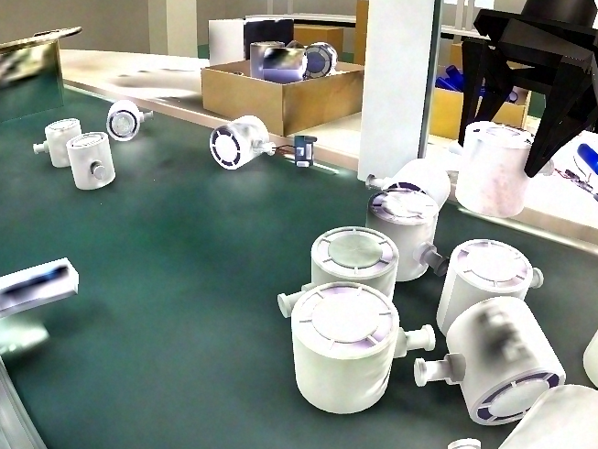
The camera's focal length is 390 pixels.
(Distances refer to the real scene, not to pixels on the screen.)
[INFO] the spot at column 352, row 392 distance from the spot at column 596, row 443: 0.117 meters
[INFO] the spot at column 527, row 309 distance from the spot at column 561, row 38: 0.172 meters
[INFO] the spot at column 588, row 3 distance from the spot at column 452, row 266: 0.213 meters
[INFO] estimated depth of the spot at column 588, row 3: 0.183 meters
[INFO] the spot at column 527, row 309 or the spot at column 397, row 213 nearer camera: the spot at column 527, row 309
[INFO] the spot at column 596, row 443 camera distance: 0.107 meters
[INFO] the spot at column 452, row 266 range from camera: 0.214 meters
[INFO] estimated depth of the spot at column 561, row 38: 0.183 meters
